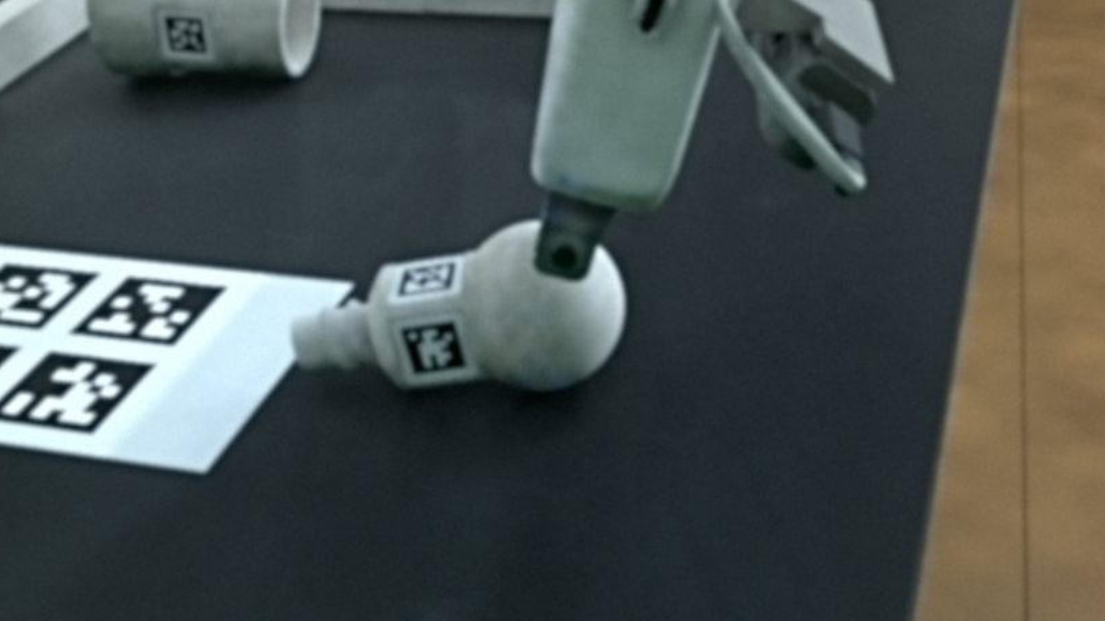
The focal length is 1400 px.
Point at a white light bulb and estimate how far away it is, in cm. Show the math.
Pixel: (498, 292)
Edges: (346, 304), (623, 307)
Apparent size = sqrt((623 - 346)**2 + (307 - 304)**2) = 277 px
Real size ~ 9.9 cm
Depth = focal length * real size / apparent size = 1400 * 9.9 / 277 = 50.0 cm
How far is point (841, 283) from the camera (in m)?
0.556
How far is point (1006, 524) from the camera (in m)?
1.571
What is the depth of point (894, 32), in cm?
76.2
